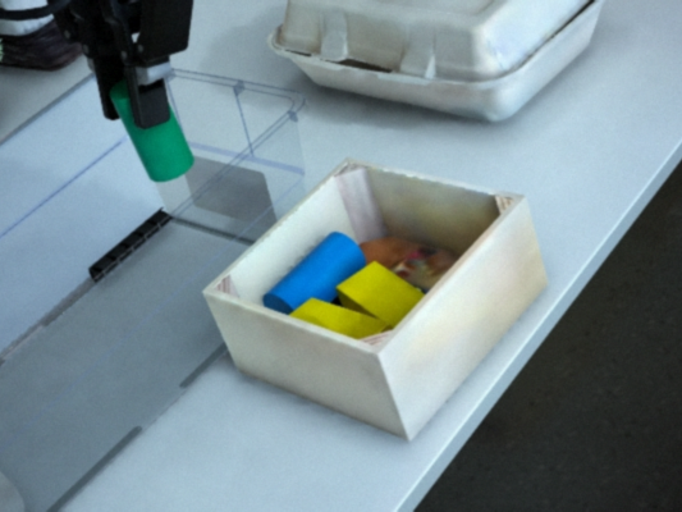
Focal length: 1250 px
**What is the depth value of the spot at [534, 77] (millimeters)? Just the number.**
847

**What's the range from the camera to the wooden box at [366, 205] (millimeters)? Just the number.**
762

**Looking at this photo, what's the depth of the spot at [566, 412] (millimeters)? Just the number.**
1645

